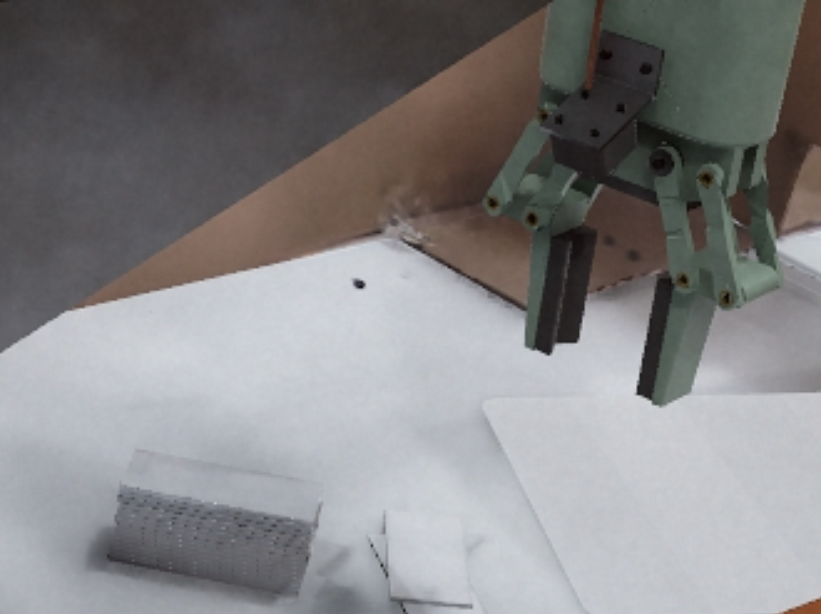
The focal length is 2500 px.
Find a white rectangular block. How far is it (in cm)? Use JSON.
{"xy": [150, 471], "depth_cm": 106.1}
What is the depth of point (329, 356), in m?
1.257
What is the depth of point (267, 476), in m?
1.066
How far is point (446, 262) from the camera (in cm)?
136.3
